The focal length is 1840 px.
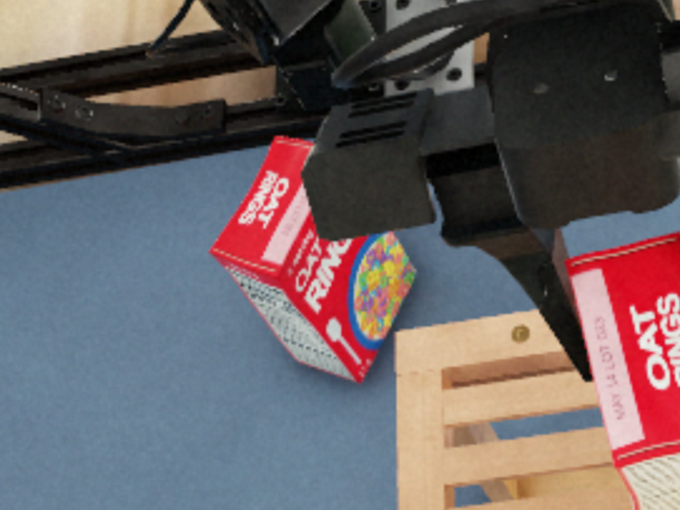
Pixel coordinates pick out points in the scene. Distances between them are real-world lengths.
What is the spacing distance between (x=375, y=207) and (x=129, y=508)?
46.2cm

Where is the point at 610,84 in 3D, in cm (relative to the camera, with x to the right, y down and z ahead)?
(7.5, -4.7, 50.6)

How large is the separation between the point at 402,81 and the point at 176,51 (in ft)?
0.430

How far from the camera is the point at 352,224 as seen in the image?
0.573 meters

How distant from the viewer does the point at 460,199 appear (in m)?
0.575

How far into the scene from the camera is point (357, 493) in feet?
3.110

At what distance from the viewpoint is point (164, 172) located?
1089mm

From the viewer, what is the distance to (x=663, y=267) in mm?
585

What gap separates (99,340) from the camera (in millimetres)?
1047

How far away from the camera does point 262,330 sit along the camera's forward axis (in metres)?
1.015

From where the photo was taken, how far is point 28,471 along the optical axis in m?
1.021

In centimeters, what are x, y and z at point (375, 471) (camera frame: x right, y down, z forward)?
(1.8, 11.2, 95.1)

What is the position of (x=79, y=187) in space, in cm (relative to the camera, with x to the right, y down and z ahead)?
(-15.3, -3.9, 110.4)

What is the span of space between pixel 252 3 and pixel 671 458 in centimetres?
43.9

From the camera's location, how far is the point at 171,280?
1.051 m

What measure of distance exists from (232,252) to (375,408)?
133 millimetres
